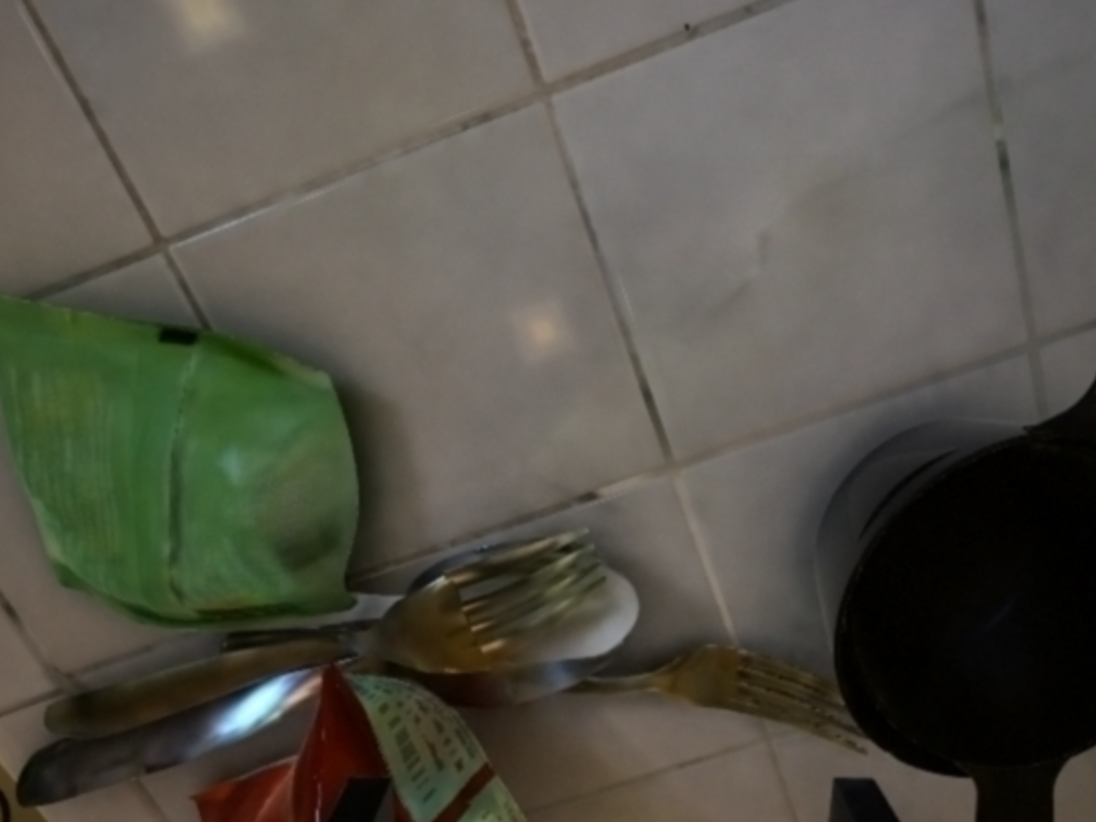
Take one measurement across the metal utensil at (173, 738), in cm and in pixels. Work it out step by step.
Real span ≈ 1.7 cm
Edge pixels: (167, 715), (181, 763)
Apparent span = sqrt((181 - 167)^2 + (763 - 715)^2) = 50 px
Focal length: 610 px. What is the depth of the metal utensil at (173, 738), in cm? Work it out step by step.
Depth = focal length * real span / apparent span = 610 * 1.7 / 50 = 20.7 cm
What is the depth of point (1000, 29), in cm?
15.7
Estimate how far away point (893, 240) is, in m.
0.172
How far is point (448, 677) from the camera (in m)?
0.197
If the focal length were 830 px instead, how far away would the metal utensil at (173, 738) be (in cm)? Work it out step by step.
Depth = focal length * real span / apparent span = 830 * 1.7 / 50 = 28.2 cm
